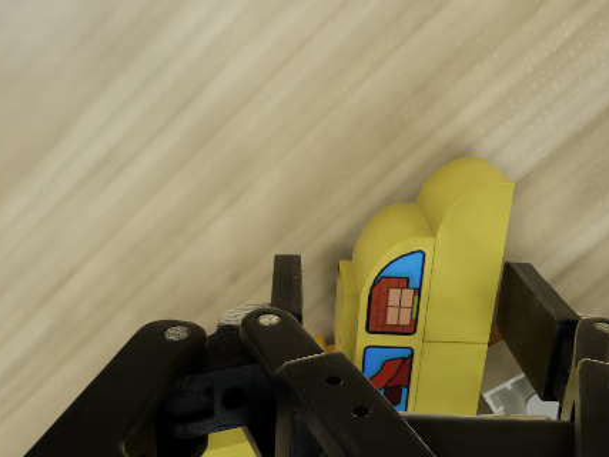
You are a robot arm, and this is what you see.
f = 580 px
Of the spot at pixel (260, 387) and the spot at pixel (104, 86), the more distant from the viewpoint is the spot at pixel (104, 86).
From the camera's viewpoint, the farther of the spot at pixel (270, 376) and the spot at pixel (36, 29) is the spot at pixel (36, 29).
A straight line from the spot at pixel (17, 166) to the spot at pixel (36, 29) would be 4 centimetres long.
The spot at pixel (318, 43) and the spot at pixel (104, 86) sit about 6 centimetres from each other.
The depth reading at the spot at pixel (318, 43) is 17 centimetres.
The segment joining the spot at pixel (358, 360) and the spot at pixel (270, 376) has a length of 7 centimetres.
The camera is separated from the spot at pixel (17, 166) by 18 centimetres.
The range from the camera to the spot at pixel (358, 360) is 17 centimetres.
